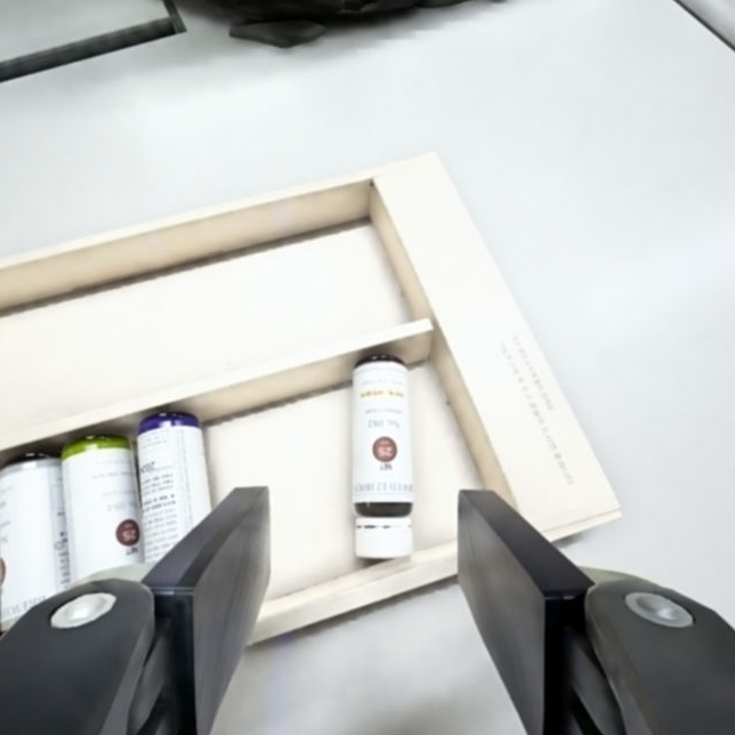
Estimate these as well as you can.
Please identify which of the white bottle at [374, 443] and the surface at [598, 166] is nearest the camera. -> The white bottle at [374, 443]
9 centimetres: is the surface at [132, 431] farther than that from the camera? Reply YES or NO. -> YES
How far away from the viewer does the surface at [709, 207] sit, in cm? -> 23 centimetres
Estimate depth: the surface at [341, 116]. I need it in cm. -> 25 centimetres
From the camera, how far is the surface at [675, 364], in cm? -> 19 centimetres
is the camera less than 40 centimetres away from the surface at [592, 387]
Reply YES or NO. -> YES
